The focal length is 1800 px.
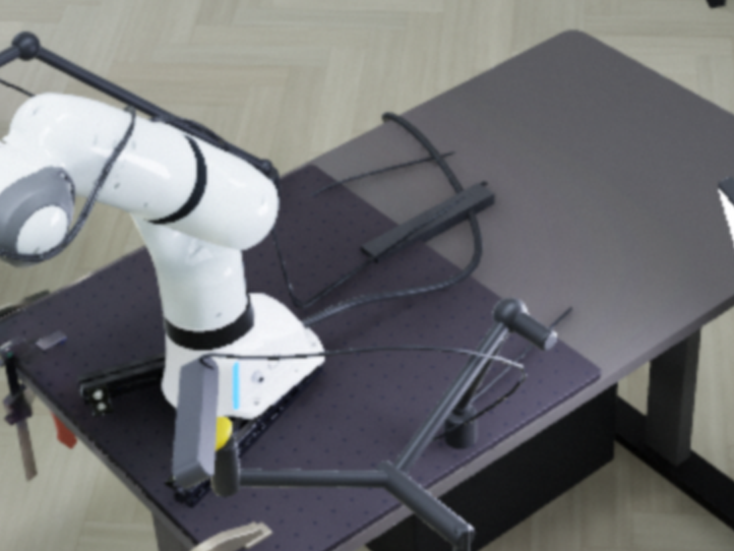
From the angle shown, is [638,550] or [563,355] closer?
[563,355]

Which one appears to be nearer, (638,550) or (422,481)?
(422,481)

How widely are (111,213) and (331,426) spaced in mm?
1775

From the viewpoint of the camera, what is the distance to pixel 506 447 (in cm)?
240.5

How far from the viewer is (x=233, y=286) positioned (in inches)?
89.92

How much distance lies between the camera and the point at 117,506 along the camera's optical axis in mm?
3371

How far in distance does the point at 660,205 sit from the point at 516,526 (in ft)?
2.61

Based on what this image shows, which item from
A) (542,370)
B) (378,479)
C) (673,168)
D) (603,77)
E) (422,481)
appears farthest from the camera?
(603,77)

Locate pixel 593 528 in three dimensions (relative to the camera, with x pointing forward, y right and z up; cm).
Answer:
(329.0, 41.2, -46.0)

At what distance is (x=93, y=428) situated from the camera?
7.986 ft

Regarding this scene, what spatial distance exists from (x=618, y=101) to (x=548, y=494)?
765 mm

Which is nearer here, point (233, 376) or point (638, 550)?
point (233, 376)

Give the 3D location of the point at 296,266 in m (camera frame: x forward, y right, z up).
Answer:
(2.678, -0.105, 0.013)

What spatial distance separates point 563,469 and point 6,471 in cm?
106.3

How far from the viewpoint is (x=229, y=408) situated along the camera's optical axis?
93.32 inches

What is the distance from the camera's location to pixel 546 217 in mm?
2759

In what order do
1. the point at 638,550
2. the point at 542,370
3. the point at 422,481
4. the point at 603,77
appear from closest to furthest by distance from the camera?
the point at 422,481 < the point at 542,370 < the point at 603,77 < the point at 638,550

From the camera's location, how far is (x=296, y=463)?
7.761 ft

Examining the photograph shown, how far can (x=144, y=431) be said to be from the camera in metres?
2.42

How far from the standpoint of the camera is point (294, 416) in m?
2.43

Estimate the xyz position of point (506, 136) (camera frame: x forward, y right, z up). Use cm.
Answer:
(292.6, 22.7, 22.6)

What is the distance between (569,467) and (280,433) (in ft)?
3.39

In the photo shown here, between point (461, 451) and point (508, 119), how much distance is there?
77.9 cm
